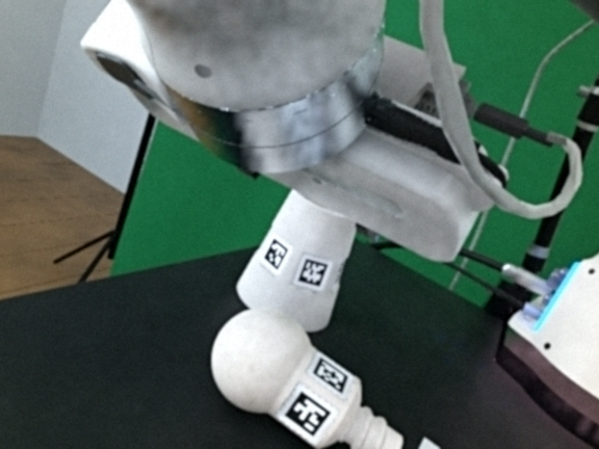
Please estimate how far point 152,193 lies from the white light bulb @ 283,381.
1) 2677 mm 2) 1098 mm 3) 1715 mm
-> 2
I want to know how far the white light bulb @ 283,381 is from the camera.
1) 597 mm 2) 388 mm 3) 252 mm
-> 3
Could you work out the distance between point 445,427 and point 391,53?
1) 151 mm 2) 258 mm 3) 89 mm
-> 2
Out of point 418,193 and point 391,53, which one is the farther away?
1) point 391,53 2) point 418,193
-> 1
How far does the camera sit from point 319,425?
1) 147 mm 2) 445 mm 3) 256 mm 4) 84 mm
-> 3
